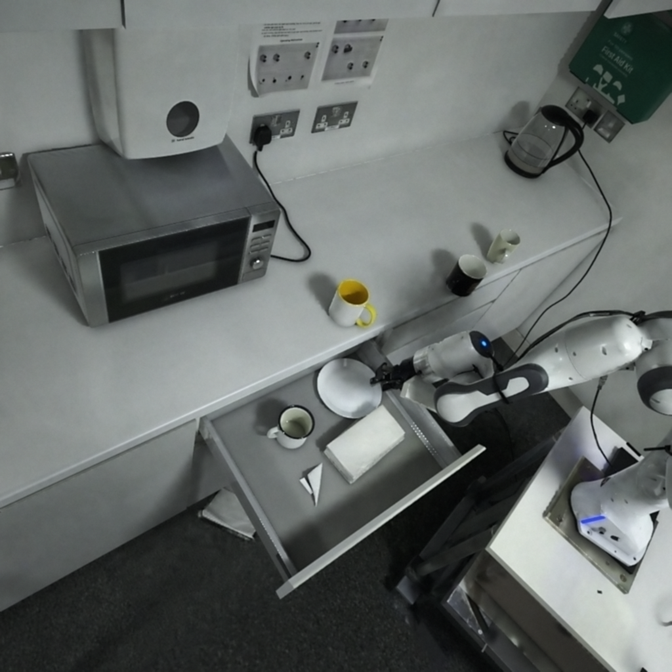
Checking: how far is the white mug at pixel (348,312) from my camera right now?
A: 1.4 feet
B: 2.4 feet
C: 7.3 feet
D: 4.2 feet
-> D
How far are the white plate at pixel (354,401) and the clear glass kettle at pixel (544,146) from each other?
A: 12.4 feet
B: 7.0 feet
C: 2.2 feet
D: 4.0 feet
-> D
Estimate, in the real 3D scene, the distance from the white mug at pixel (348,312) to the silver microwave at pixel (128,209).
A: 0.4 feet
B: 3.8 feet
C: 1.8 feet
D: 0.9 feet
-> C
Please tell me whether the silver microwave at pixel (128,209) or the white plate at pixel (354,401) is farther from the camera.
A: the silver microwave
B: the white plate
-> B
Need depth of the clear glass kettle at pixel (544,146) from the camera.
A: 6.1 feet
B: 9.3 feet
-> A
